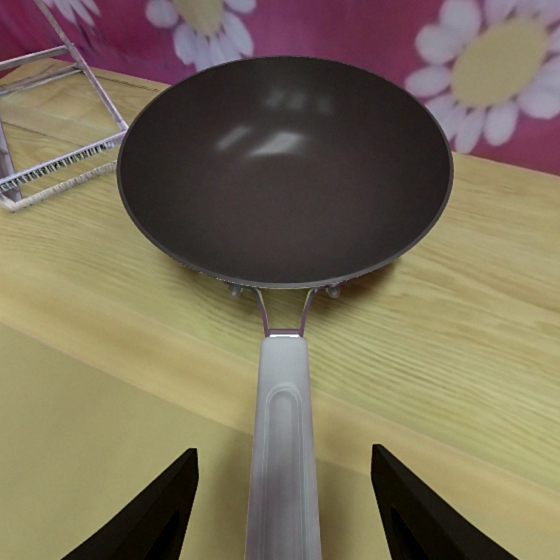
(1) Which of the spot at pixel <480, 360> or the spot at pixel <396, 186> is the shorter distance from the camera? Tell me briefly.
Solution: The spot at pixel <480, 360> is nearer.
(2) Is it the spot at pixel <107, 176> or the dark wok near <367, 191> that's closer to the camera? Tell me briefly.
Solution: It looks like the dark wok near <367, 191> is nearer.
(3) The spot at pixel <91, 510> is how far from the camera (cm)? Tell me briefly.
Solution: Roughly 19.0 cm.
